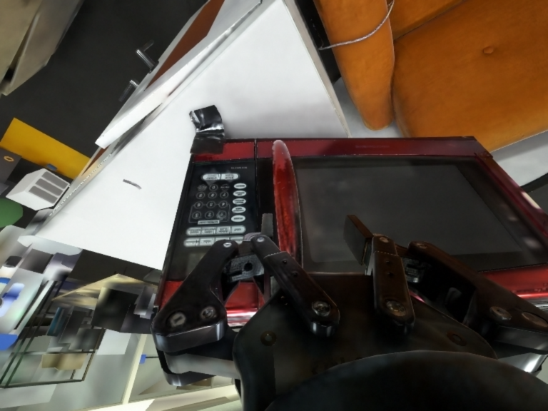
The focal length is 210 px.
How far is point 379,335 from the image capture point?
6.8 cm

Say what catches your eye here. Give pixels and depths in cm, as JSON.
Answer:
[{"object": "white flat panel", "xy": [183, 63], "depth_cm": 34.4}]

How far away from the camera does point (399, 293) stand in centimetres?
7.7

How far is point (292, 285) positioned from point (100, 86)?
179.8 centimetres

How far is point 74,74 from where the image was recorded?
4.030 feet

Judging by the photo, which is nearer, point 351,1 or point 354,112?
point 351,1

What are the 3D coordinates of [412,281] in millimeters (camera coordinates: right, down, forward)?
(79, 43, 118)

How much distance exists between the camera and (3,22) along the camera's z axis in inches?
22.83

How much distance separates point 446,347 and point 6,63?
1.306 metres

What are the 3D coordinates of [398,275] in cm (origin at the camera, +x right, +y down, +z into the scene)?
(5.2, 2.9, 8.6)

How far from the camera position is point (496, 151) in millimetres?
709

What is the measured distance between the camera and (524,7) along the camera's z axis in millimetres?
589

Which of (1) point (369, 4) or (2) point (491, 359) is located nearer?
(2) point (491, 359)

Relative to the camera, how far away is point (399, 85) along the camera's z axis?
0.750 metres

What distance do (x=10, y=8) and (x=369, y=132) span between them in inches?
50.22

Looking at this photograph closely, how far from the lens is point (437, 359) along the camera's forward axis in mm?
36

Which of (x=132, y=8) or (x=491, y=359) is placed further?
(x=132, y=8)

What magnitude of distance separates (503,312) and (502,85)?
0.892 metres
